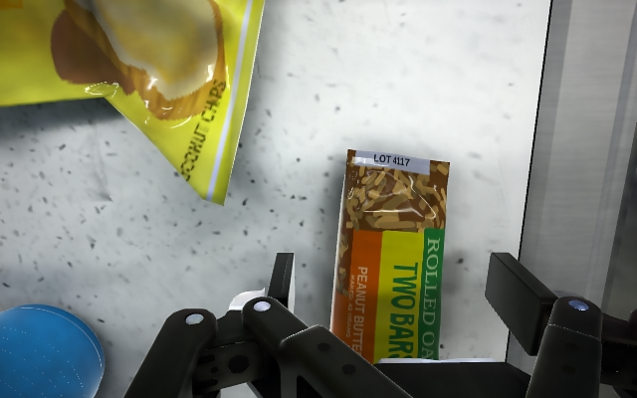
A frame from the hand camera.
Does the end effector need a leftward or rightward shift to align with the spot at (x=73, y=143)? Left
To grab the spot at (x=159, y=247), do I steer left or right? Left
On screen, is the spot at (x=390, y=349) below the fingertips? Yes
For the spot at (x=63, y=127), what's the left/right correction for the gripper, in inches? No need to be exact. 5 in left
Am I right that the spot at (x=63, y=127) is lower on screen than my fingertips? No
